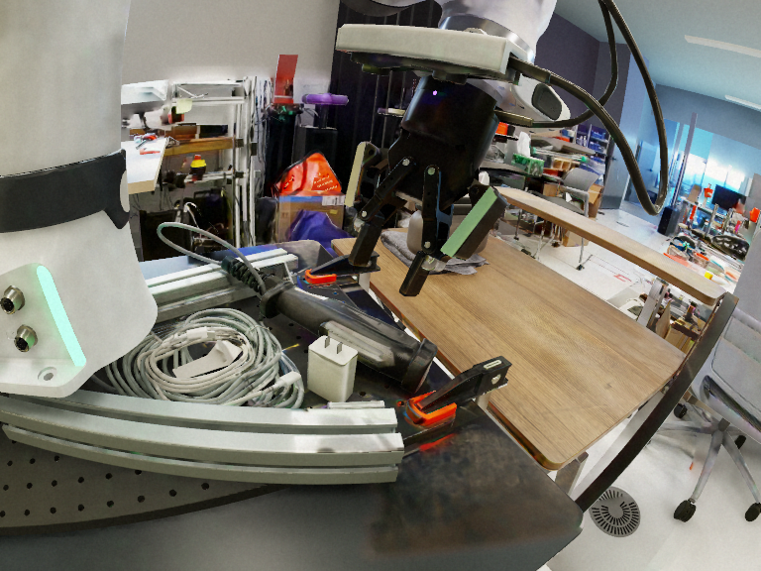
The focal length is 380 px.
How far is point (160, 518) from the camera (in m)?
0.201
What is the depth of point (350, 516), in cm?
23.3
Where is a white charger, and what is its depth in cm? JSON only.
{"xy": [330, 386], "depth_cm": 30.7}
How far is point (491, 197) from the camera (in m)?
0.252
